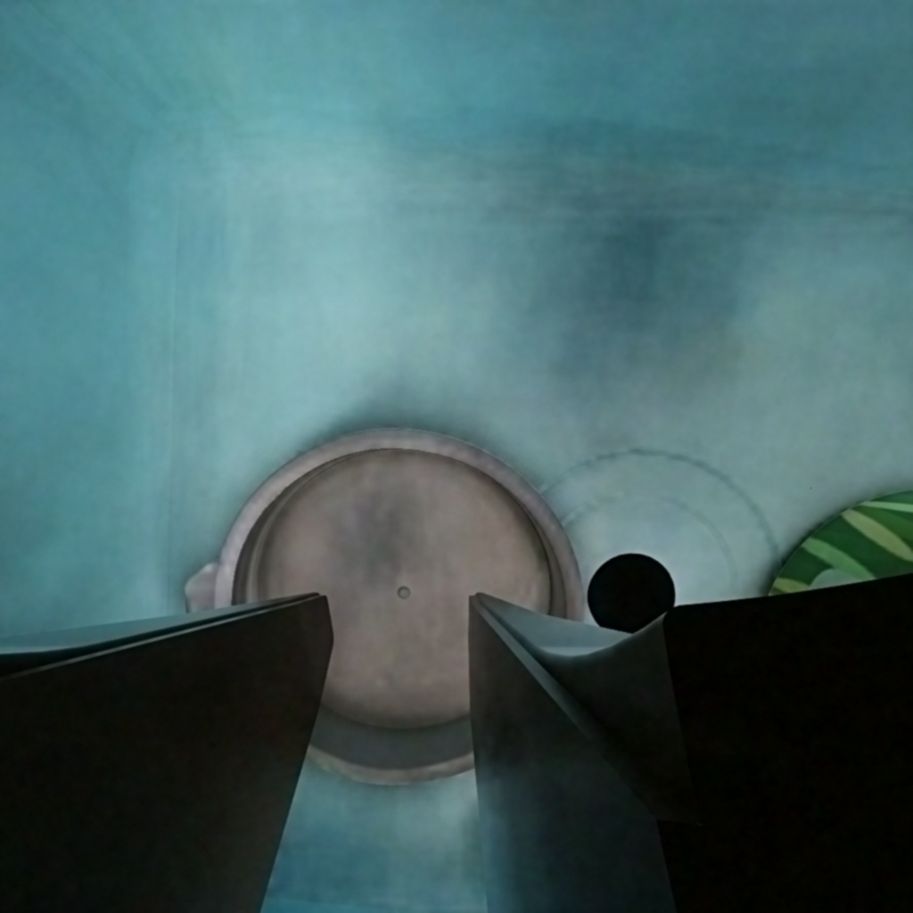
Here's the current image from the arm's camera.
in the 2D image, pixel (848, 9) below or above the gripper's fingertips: above
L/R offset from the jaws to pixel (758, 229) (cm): right: 6.5
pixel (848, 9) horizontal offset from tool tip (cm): right: 5.8
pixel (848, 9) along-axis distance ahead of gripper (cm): 2.0
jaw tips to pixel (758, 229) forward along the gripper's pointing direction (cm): 4.2
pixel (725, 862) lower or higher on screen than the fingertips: lower
